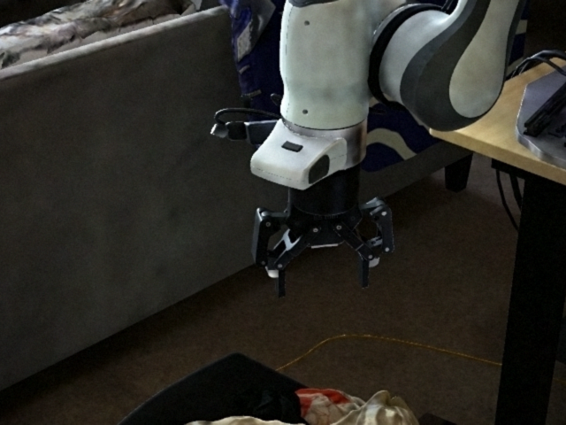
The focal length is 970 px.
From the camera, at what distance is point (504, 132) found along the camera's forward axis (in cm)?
143.3

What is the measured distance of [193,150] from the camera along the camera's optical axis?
1908mm

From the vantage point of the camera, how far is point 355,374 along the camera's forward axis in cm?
211.1

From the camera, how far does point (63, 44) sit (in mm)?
1654

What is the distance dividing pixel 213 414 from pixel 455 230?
1.45 meters

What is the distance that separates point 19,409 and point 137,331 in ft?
1.10

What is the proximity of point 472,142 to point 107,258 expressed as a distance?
2.643 feet

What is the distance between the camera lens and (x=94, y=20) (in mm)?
1709

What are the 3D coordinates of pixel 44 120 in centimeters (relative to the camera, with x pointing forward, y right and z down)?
(160.9, -39.2, -15.1)

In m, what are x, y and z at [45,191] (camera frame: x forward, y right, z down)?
(1.695, -0.411, -0.036)

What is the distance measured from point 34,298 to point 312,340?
673 mm

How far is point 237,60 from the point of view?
1809 mm

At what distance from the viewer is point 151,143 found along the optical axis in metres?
1.82

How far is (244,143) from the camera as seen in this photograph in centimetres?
200.9

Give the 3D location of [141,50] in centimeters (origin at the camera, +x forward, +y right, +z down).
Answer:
(167.5, -24.2, -27.7)

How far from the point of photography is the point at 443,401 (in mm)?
2030

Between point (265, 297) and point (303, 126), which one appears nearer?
point (303, 126)

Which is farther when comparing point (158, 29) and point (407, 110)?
point (158, 29)

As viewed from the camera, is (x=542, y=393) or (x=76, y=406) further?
(x=76, y=406)

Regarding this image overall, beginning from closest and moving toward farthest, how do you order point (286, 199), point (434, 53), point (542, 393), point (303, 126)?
point (434, 53), point (303, 126), point (542, 393), point (286, 199)

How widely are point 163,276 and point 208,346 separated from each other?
0.24 metres

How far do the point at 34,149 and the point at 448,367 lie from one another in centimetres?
102.4

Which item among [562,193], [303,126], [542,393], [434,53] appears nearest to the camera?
[434,53]
